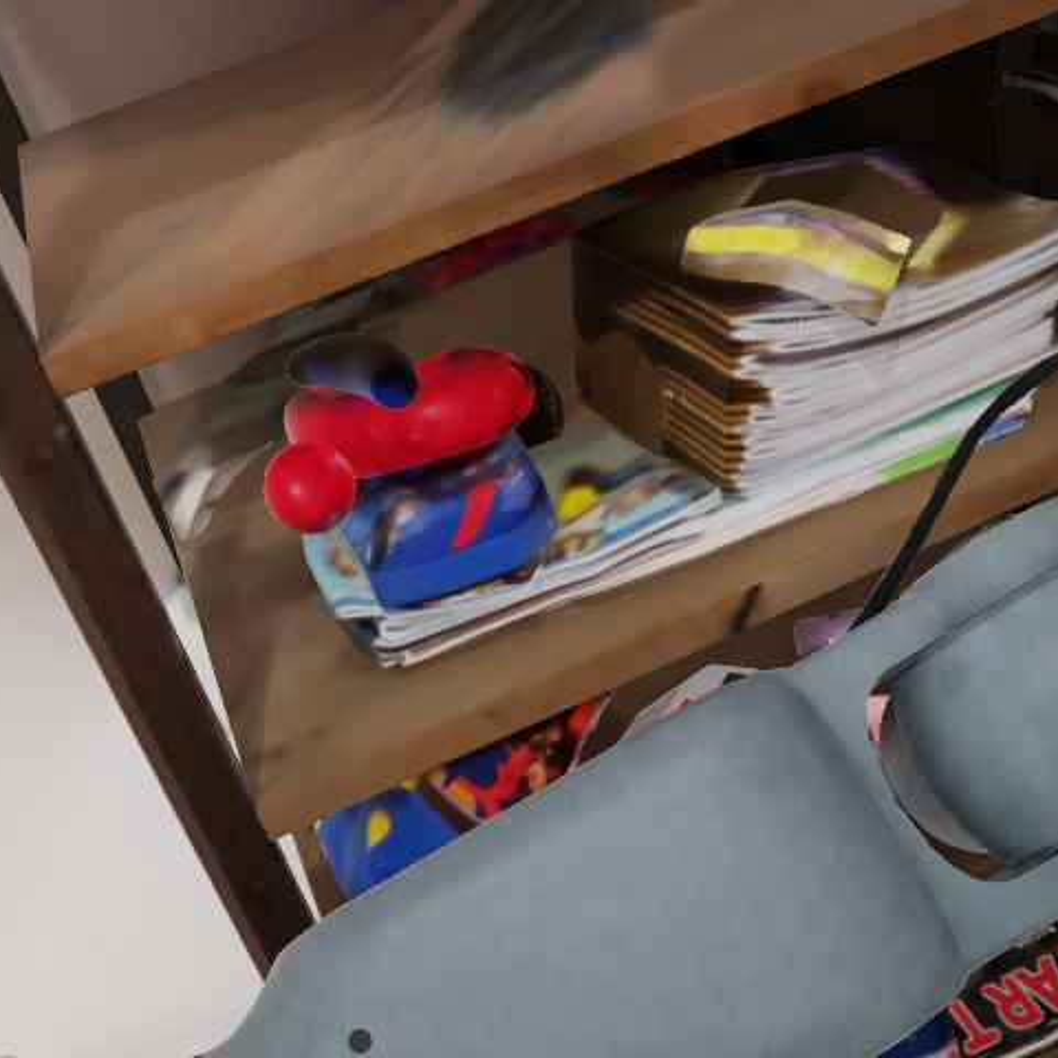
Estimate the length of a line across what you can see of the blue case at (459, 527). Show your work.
True size ≈ 8.9 cm
Opposite edges: (350, 562), (550, 500)
Apparent size = sqrt((550 - 350)^2 + (562 - 500)^2) = 209 px
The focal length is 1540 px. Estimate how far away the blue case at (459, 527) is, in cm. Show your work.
Depth = focal length * true size / apparent size = 1540 * 8.9 / 209 = 65.6 cm
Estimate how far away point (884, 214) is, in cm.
70.0
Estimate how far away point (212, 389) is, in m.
1.003
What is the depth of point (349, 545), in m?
0.650
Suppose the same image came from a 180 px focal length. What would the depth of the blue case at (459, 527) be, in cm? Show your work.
Depth = focal length * true size / apparent size = 180 * 8.9 / 209 = 7.7 cm
